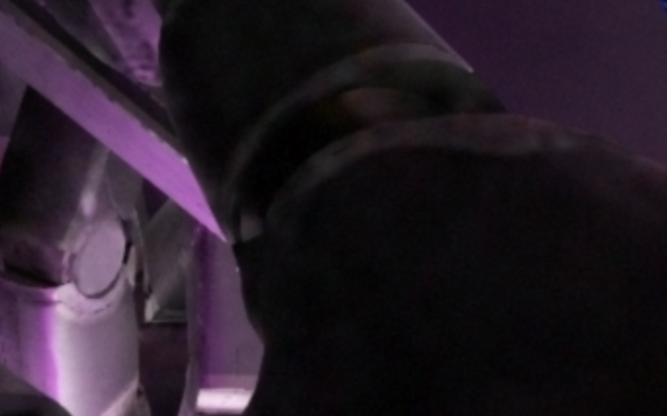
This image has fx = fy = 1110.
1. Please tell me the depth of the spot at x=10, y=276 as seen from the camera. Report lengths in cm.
15.3 cm
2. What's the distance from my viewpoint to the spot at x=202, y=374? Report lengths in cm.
19.8 cm
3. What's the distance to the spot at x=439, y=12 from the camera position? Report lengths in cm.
33.3 cm
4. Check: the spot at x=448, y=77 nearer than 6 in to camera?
yes
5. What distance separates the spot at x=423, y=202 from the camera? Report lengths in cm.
6.6 cm
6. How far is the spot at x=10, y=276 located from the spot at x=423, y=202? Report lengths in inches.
4.0 in
